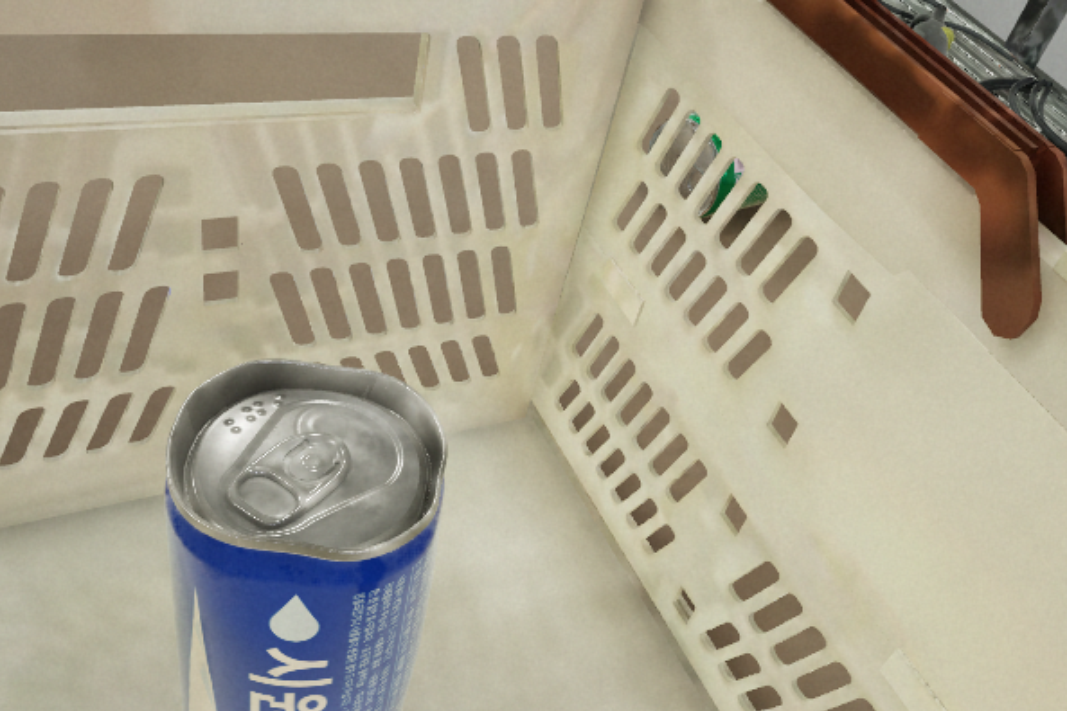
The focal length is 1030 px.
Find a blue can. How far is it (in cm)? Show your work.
Position in the image: (288, 485)
Endpoints: (173, 598), (424, 620)
Span in pixels = sqrt((424 - 173)^2 + (620 - 598)^2) = 252 px
Real span ≈ 4.9 cm
Depth = focal length * real span / span in pixels = 1030 * 4.9 / 252 = 20.0 cm
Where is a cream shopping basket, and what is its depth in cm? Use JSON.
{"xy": [1028, 573], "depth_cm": 21.1}
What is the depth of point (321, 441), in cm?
19.9
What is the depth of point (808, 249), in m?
0.55
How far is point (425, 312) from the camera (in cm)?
33.0
